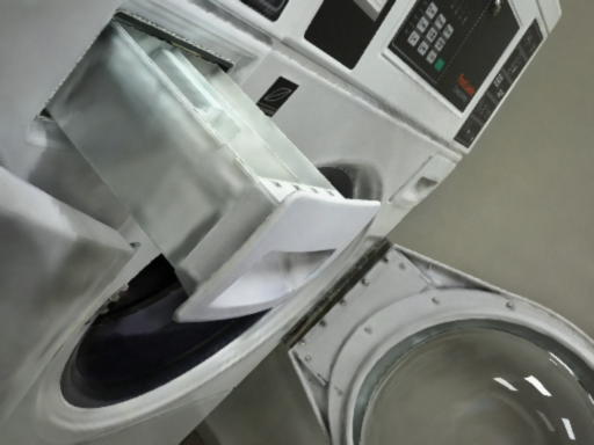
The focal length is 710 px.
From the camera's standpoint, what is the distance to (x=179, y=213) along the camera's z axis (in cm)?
35.9

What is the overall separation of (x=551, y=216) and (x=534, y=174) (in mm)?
76

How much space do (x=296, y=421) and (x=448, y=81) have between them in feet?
2.550

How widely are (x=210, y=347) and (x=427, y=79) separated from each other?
54.2 cm

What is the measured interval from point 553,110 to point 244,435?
839 mm

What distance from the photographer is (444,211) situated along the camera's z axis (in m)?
1.261

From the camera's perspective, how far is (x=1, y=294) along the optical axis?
37.9 centimetres

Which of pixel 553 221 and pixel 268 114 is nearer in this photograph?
pixel 268 114

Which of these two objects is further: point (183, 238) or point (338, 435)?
point (338, 435)

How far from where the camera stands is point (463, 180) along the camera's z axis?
1.249m

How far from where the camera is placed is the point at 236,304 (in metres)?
0.383

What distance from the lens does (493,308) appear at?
1.104 m

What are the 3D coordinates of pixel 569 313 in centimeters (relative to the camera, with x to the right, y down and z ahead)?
(44.8, 15.0, 117.0)

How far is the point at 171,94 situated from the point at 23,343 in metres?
0.197

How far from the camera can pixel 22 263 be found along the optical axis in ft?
1.190

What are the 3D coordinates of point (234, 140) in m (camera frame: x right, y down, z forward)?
(-0.036, -0.047, 0.412)

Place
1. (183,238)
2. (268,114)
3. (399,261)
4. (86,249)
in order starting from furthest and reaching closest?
(399,261)
(268,114)
(86,249)
(183,238)

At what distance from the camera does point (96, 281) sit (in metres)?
0.481

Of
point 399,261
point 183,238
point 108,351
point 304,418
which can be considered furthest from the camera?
point 304,418

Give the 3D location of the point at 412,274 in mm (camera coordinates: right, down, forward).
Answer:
(187, 84, 1151)

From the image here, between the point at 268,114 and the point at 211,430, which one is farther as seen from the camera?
the point at 211,430

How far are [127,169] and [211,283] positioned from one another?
0.272 ft

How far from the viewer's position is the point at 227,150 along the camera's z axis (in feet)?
1.143
